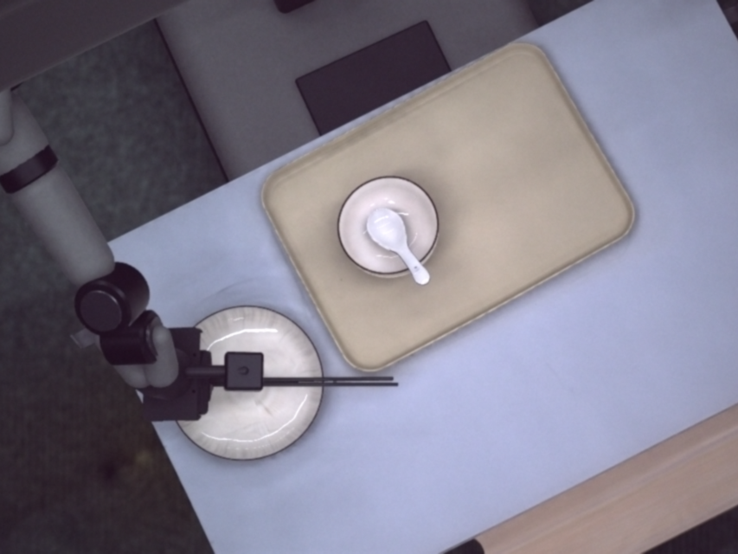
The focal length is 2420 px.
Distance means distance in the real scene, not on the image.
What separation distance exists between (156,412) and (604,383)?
20.26 inches

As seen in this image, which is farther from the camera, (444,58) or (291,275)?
(444,58)

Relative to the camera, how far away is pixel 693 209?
9.171 feet

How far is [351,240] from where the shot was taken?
9.161ft

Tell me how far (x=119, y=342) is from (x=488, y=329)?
47.0 cm

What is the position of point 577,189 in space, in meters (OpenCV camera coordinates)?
(0.242, -0.102, 2.810)

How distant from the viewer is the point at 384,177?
2.76 m

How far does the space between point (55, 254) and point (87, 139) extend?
104.8 centimetres

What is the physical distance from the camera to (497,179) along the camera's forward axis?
282.1cm

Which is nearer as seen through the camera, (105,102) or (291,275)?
(291,275)

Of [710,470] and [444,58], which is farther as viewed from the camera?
[444,58]

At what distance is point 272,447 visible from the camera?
2.76 metres

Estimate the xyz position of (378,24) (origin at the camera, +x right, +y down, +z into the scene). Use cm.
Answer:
(1.3, -34.5, 331.2)

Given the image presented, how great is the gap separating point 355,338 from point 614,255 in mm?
315

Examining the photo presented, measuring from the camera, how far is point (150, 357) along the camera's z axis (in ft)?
8.35

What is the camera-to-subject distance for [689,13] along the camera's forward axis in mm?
2848

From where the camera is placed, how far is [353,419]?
9.106ft
